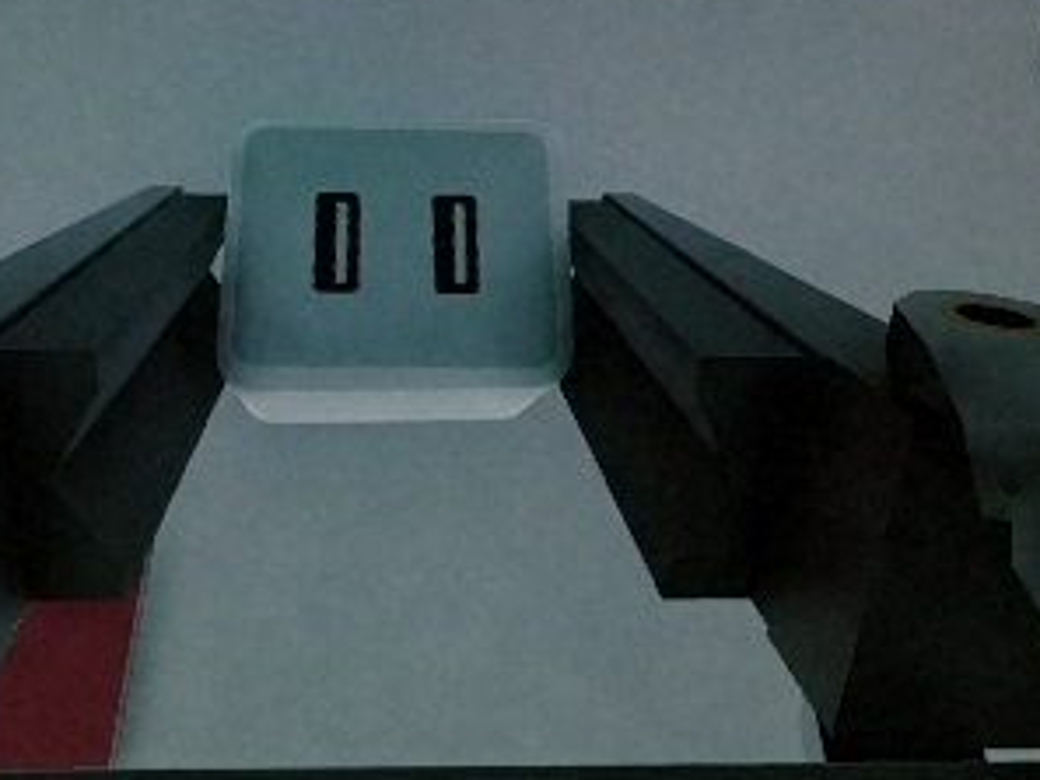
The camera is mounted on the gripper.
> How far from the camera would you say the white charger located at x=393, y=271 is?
About 0.092 metres.
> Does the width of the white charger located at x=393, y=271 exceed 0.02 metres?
yep
